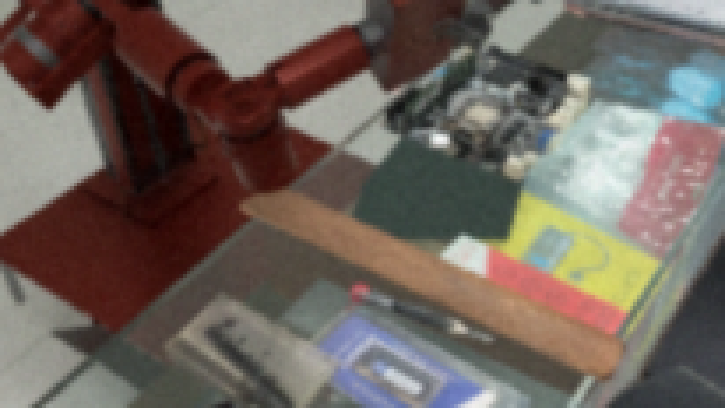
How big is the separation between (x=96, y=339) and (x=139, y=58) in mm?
901

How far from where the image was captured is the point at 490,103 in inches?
39.26

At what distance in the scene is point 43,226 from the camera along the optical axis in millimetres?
1697

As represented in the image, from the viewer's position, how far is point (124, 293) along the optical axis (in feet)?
5.116

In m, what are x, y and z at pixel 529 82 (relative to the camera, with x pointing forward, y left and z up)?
(1.036, -0.186, 0.133)

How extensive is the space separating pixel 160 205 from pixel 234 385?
1.015 meters

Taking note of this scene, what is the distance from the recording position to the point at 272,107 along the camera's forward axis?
798 millimetres

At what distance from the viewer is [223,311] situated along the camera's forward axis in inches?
30.86

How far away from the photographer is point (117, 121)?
61.95 inches

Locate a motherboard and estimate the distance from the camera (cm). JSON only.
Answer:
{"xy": [540, 121], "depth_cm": 96.7}

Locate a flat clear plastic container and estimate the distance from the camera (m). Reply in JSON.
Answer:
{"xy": [248, 346], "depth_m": 0.756}

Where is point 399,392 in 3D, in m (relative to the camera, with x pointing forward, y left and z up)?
(0.716, -0.029, -0.145)

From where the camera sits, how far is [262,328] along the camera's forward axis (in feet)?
2.523

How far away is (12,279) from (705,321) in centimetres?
124.3

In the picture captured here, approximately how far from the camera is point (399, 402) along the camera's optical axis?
712 millimetres

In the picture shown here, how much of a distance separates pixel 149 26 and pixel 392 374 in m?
0.401
